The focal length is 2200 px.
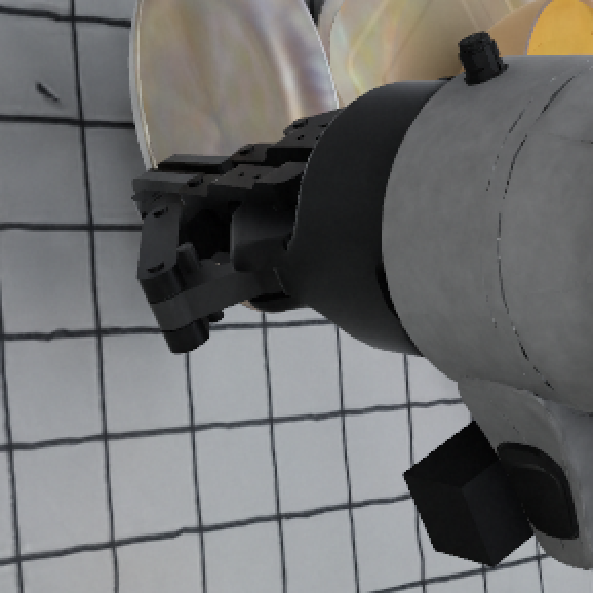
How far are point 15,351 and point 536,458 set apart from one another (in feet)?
0.878

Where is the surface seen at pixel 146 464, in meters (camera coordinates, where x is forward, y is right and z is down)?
(0.814, -0.055, 0.062)

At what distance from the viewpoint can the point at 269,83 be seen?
81.1 centimetres

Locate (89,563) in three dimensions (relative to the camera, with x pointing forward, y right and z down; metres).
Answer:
(0.786, -0.074, 0.095)

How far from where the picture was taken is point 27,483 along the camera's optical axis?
76.6 centimetres

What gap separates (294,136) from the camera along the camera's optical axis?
25.82 inches

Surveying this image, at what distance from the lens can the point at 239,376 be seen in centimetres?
85.9

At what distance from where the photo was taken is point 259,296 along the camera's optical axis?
2.001 ft

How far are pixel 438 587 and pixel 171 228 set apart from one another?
36.0 cm

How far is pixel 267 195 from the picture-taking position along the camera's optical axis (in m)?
0.621

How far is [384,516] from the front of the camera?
92.6cm

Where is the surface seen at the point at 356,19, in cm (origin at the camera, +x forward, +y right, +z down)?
(93.8, 2.5, -11.8)

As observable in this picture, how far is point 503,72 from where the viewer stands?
1.774 feet

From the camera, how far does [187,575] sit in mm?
825
